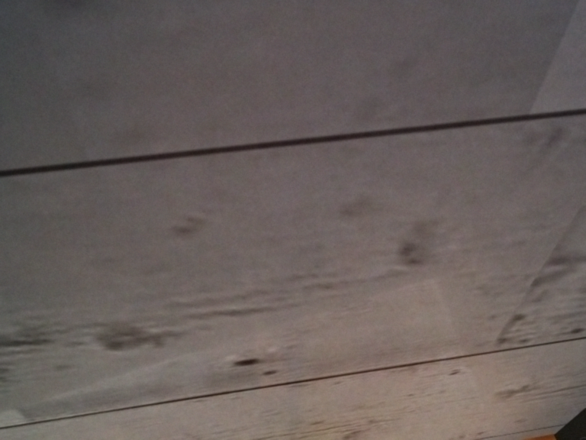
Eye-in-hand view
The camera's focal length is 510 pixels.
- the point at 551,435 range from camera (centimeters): 28.2
